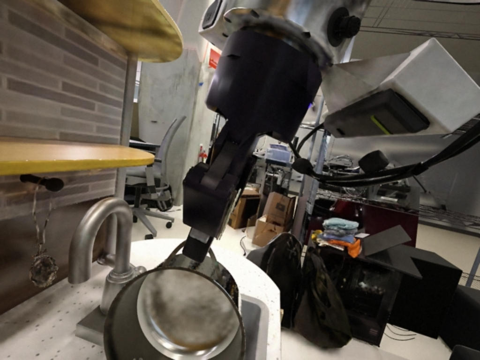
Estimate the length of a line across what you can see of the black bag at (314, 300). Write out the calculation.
Actual size ≈ 25.5 cm
Opposite edges: (292, 310), (337, 292)
Size in the image = √((337 - 292)² + (310 - 292)²) = 48 px
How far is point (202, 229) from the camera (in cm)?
14.5
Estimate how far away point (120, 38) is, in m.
0.316
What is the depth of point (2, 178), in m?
0.230
